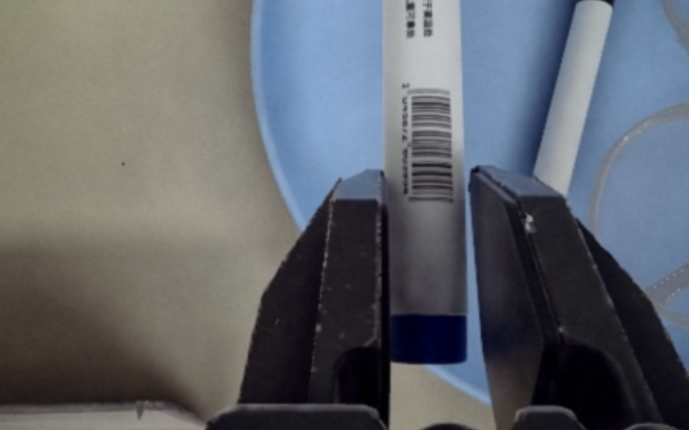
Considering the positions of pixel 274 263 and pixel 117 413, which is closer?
pixel 117 413

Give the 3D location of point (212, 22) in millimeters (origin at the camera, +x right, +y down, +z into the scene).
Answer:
(-38, -55, 184)

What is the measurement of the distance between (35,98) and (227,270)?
7.4 cm

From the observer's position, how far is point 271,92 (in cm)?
15.8

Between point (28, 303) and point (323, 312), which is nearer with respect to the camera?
point (323, 312)

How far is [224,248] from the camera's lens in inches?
6.91

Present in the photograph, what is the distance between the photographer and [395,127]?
4.14 inches

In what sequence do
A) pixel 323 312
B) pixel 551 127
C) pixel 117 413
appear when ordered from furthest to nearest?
pixel 551 127 → pixel 117 413 → pixel 323 312

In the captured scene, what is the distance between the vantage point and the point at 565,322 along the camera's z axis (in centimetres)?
6.2

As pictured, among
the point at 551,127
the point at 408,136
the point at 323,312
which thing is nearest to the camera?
the point at 323,312

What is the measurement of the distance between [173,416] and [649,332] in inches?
3.86

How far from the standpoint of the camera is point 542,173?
16.1cm

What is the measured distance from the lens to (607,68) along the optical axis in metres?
0.17

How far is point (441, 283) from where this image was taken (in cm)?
9.9

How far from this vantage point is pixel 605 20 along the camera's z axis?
6.48 inches

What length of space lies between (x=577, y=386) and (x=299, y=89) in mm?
119

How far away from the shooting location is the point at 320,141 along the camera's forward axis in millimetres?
166

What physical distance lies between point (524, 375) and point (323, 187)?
98 mm

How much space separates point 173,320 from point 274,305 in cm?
10.8

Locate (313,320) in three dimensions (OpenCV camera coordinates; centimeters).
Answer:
(-0.3, 1.2, 7.2)

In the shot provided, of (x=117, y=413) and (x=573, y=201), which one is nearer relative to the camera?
(x=117, y=413)

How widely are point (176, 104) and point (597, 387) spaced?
5.82 inches

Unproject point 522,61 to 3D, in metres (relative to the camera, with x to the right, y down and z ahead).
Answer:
(0.048, -0.042, 0.174)
